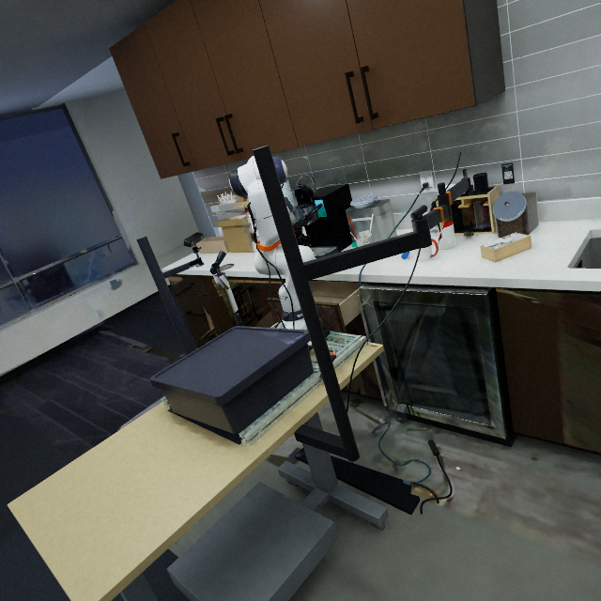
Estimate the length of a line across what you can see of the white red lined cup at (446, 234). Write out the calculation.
Actual size ≈ 13.8 cm
Opposite edges: (446, 221), (446, 249)
Apparent size = 249 - 221 = 28 px
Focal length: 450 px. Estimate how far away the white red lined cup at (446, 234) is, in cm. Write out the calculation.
Distance = focal length · actual size / apparent size = 450 · 13.8 / 28 = 221.8 cm
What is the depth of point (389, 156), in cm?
245.7
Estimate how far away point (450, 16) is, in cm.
165.1
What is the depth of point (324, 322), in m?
2.119
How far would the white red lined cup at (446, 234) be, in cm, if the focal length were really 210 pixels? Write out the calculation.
Distance = focal length · actual size / apparent size = 210 · 13.8 / 28 = 103.5 cm
